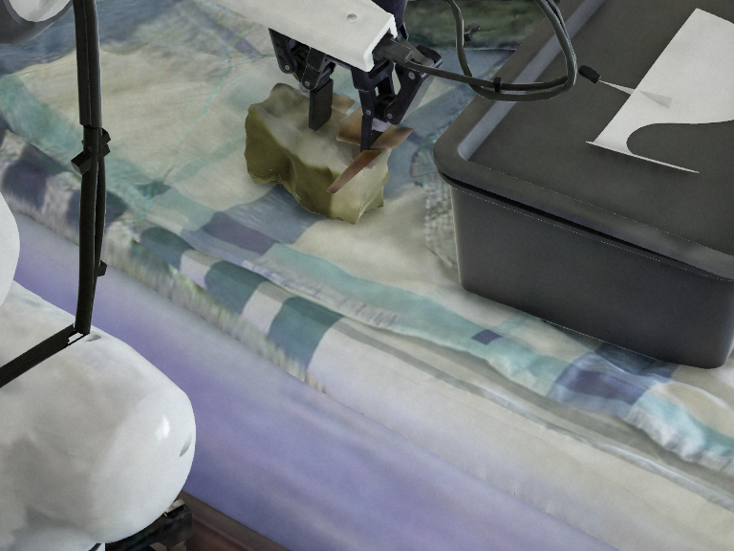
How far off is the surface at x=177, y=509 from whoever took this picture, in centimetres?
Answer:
152 centimetres
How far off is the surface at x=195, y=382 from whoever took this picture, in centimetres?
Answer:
150 centimetres
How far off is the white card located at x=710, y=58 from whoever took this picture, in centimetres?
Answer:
153 centimetres
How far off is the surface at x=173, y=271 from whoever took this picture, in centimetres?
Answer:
149 centimetres
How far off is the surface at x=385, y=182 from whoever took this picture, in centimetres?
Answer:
154 centimetres
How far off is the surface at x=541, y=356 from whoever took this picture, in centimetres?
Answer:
142 centimetres
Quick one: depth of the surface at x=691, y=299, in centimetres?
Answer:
138 centimetres
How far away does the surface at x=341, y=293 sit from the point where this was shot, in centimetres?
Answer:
146 centimetres
